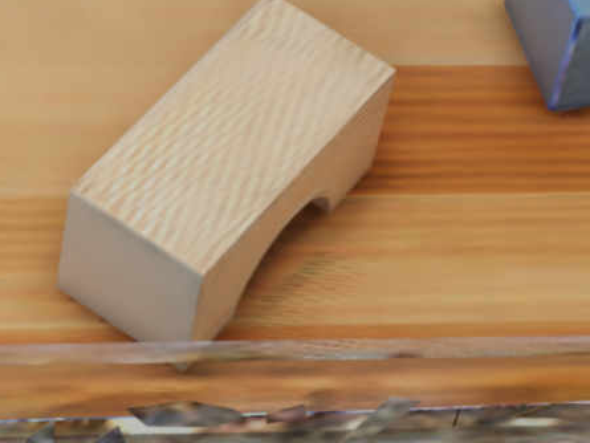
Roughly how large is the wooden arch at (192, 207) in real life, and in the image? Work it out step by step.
Actual span ≈ 6.7 cm
Edge pixels: (96, 312), (347, 39)
Apparent span = √((347 − 96)² + (312 − 39)²) = 371 px
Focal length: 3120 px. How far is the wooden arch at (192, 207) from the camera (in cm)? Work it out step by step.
Depth = focal length × actual span / apparent span = 3120 × 6.7 / 371 = 56.3 cm
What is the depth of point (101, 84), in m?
0.59
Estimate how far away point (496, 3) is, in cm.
62.0
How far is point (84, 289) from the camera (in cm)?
55.2
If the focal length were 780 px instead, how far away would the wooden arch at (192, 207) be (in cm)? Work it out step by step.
Depth = focal length × actual span / apparent span = 780 × 6.7 / 371 = 14.1 cm
